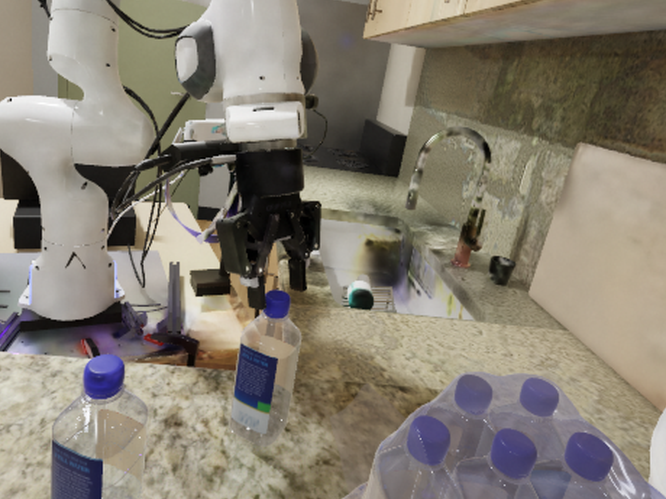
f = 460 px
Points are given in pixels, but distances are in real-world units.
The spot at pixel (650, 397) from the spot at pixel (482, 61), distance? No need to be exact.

1.07 m

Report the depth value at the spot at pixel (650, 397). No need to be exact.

0.81 m

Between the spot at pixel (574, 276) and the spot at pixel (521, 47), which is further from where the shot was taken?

The spot at pixel (521, 47)

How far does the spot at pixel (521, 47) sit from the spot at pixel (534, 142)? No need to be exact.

0.30 m

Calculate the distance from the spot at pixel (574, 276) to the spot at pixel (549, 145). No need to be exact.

0.34 m

